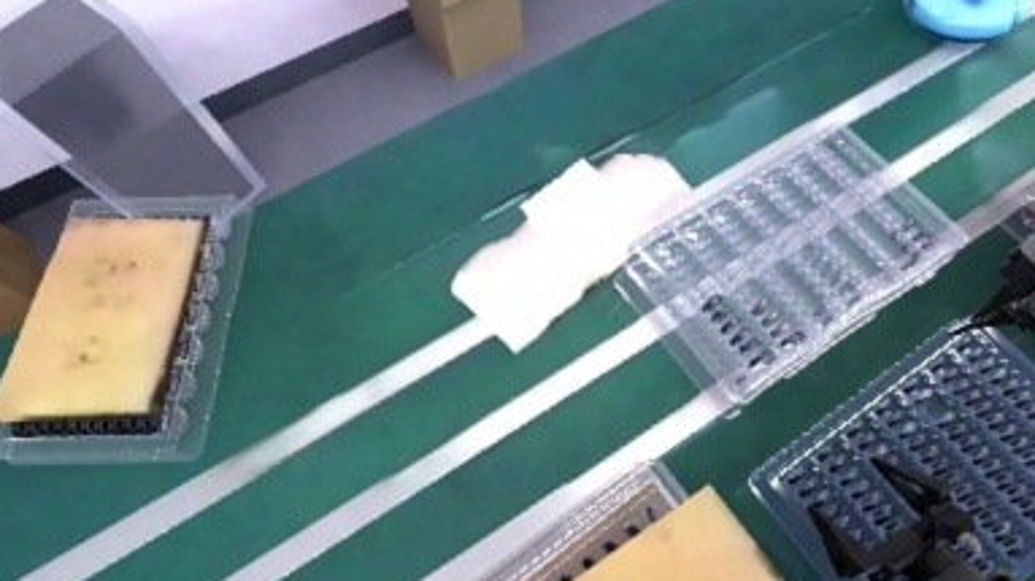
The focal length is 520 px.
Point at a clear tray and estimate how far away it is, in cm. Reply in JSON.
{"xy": [625, 282], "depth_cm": 80.7}
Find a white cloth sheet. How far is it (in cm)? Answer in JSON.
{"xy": [593, 217], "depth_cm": 87.8}
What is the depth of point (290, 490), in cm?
72.9
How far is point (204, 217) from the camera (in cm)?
84.9
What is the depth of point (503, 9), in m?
1.85
